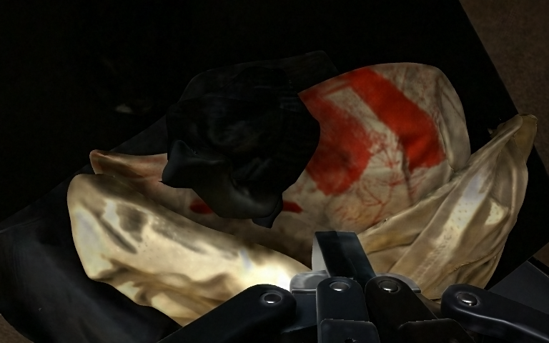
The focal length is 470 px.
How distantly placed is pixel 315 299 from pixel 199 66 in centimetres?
26.6

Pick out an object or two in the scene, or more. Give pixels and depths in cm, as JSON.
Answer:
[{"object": "dark crumpled cloth", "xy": [269, 126], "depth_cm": 24.6}]

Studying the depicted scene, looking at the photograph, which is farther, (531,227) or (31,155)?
(531,227)

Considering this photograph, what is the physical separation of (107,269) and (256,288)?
0.17 meters

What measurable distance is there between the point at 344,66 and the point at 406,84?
8.3cm

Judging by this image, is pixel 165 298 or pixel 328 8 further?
pixel 328 8

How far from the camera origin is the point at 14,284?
1.093ft

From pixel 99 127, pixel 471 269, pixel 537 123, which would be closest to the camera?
pixel 471 269

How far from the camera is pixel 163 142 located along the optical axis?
1.101 ft

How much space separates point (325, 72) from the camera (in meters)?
0.31

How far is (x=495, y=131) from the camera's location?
362 millimetres

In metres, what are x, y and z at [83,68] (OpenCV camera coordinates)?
(-0.137, -0.074, 0.336)

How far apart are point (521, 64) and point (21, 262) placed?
2.802ft

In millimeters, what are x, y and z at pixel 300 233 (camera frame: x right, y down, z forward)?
(17, 40, 301)

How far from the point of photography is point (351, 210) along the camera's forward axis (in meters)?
0.28

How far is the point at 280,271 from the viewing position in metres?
0.26

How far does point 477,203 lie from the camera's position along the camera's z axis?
29.4cm

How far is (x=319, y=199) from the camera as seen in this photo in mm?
291
